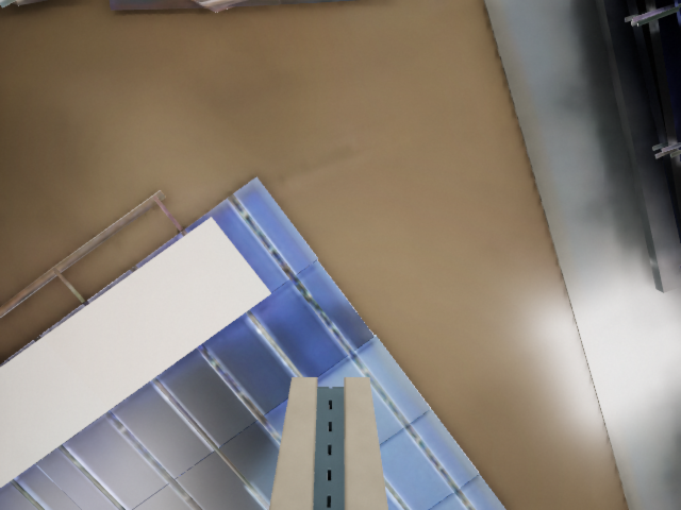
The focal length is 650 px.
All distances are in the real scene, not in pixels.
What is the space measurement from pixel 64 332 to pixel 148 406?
34 millimetres

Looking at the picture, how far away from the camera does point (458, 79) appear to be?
0.192 meters

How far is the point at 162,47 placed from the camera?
180 millimetres

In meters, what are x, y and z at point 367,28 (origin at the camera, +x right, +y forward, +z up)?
(0.008, 0.186, 0.065)

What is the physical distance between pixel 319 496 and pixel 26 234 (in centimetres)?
13.5

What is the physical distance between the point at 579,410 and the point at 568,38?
12.4 cm

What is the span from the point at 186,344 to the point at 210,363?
0.010 meters

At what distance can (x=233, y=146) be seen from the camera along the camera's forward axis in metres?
0.188

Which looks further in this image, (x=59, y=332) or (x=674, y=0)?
(x=59, y=332)

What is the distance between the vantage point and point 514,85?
0.634 feet

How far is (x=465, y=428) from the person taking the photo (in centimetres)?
22.0

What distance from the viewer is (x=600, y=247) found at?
20.9 cm

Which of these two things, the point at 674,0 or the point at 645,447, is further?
the point at 645,447

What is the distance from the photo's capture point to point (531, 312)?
0.699 feet

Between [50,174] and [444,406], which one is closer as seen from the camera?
[50,174]

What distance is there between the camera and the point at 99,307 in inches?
7.51

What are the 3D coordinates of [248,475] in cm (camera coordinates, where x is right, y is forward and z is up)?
(-3.0, 21.2, -7.2)
